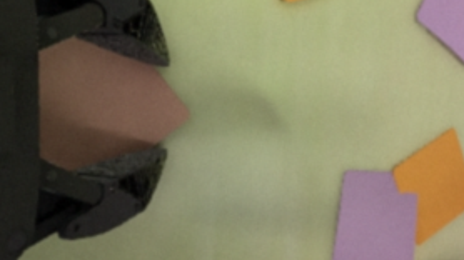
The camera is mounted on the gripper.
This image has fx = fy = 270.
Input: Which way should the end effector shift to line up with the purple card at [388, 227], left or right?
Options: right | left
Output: right
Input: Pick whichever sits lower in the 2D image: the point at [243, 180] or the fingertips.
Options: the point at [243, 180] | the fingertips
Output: the point at [243, 180]
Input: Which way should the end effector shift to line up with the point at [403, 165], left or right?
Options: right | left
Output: right
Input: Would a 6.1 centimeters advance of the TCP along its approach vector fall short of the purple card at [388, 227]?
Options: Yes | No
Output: Yes
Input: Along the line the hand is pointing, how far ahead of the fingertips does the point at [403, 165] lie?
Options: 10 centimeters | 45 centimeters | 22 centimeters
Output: 10 centimeters
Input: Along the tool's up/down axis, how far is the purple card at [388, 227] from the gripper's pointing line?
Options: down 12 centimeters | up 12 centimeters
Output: down 12 centimeters
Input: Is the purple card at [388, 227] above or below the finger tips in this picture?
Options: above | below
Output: below
